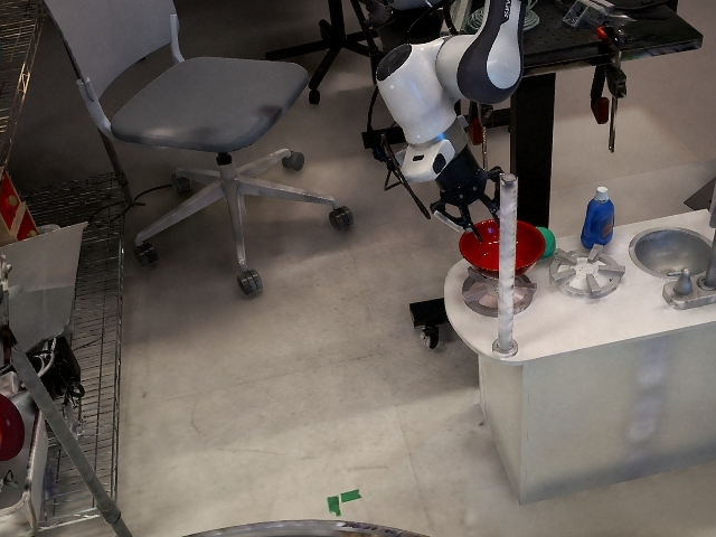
(1) Tell me the distance from the viewpoint to the blue bottle seen at (599, 232). Use meters. Digits only.
Solution: 1.53
(2) Range to the point at (366, 346)? Use meters. Digits only.
Solution: 2.04
(3) distance from camera to the point at (252, 276)? Use meters. Digits only.
Solution: 2.22
